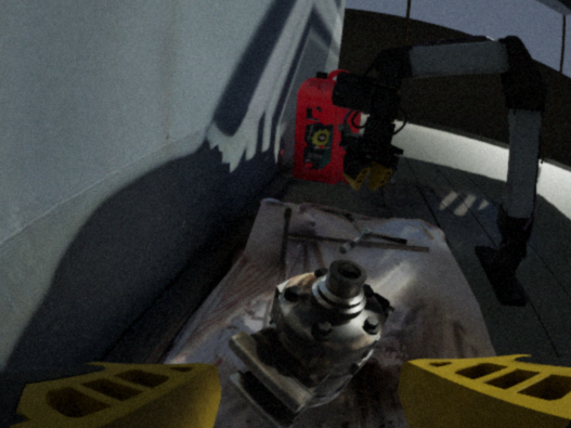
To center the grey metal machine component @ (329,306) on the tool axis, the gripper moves 1.9 cm to the right and 2.5 cm down.
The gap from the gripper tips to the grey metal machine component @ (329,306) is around 12.5 cm.
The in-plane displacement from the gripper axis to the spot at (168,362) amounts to 15.8 cm to the left and 13.9 cm down.
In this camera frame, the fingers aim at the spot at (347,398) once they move down.
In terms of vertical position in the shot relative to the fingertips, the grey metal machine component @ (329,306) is further up.
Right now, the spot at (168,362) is 27.7 cm from the gripper tips.
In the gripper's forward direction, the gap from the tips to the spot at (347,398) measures 16.9 cm.
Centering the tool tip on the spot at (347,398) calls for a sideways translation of 5.0 cm to the right.
